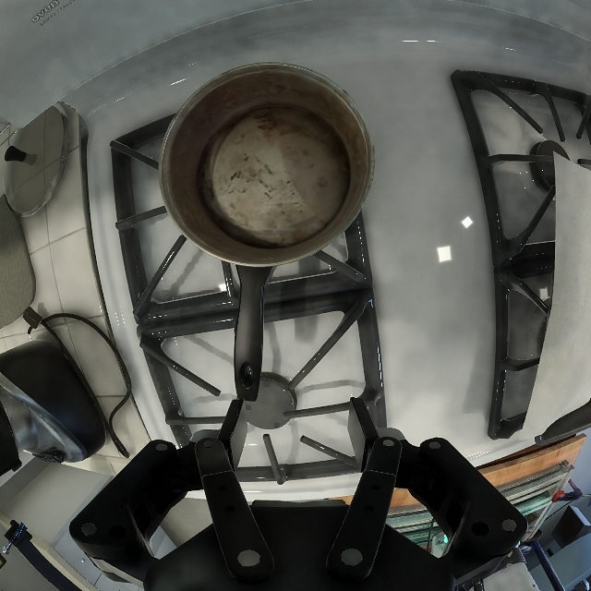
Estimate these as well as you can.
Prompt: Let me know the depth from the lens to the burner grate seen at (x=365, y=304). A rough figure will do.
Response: around 27 cm

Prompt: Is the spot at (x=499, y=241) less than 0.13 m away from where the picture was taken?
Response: no

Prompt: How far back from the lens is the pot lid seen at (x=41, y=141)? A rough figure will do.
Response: around 24 cm

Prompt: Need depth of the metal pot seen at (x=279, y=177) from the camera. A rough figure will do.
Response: around 24 cm

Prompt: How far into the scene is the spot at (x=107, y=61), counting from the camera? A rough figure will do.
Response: around 14 cm

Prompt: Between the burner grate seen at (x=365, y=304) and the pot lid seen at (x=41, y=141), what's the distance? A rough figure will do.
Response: around 44 cm

